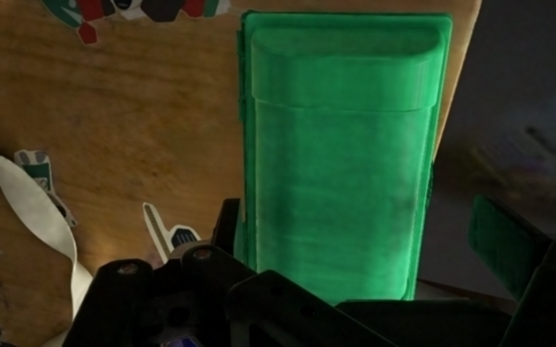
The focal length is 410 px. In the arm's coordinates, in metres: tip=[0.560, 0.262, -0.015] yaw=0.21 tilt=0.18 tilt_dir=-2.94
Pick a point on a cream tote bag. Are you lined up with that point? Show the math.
Cream tote bag: at (19, 185)
Going straight down, the gripper lands at: (351, 155)
Gap right in the picture: about -0.221 m
Gap up in the picture: about -0.029 m
Picture right, in the arm's axes = (cos(yaw), sin(yaw)) = (cos(0.21), sin(0.21)) = (0.978, 0.208)
Picture up, in the arm's axes = (-sin(yaw), cos(yaw)) = (-0.208, 0.978)
Move = gap right * picture right + gap up * picture up = -0.221 * (0.978, 0.208) + (-0.029) * (-0.208, 0.978) = (-0.210, -0.074) m
Goal = tip + move = (0.560, 0.262) + (-0.210, -0.074) = (0.350, 0.188) m
Distance to move = sqrt((-0.210)^2 + (-0.074)^2) = 0.223 m
Lined up (within 0.02 m)? 0.223 >= 0.02, so no
